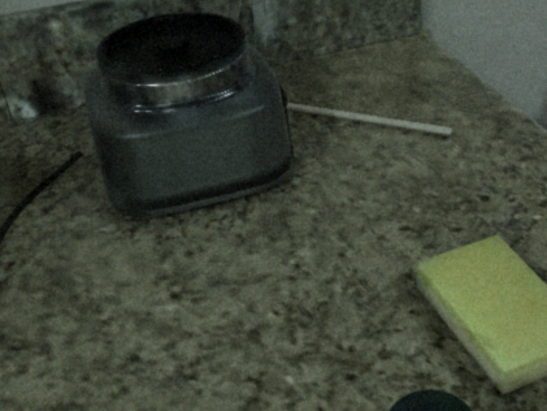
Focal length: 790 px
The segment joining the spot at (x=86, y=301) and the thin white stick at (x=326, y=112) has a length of 30.5 cm.
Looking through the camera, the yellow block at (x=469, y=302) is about 50.9 cm away.
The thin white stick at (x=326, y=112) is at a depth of 77.1 cm.
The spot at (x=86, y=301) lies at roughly 59.0 cm from the camera.
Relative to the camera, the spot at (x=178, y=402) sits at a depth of 50.1 cm.
